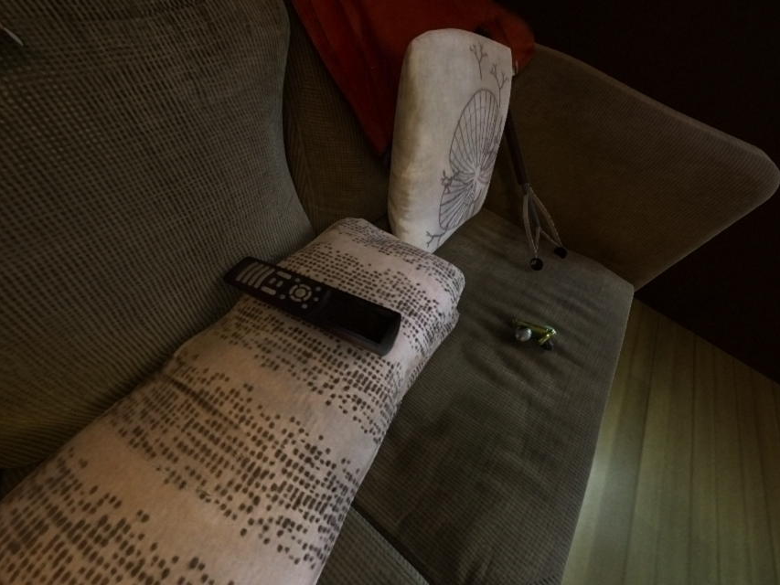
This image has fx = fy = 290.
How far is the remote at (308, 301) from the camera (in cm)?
36.7
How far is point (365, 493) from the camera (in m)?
0.428
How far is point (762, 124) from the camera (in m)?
0.949
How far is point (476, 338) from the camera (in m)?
0.593
